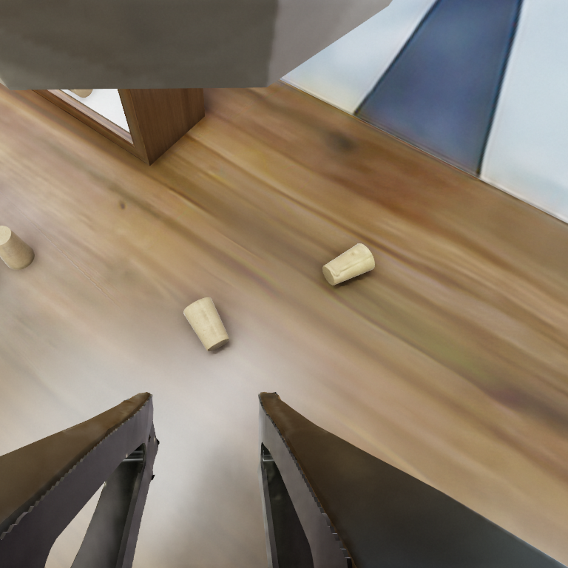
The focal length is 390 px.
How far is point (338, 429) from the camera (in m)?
0.24
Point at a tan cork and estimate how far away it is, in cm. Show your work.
Pixel: (202, 309)
Endpoints: (195, 301), (218, 347)
Span in pixels = √((218 − 195)² + (347 − 301)²) = 51 px
Real span ≈ 3.4 cm
Depth = focal length × real span ÷ span in pixels = 390 × 3.4 ÷ 51 = 26.0 cm
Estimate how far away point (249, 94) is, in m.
0.36
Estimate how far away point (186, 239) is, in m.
0.30
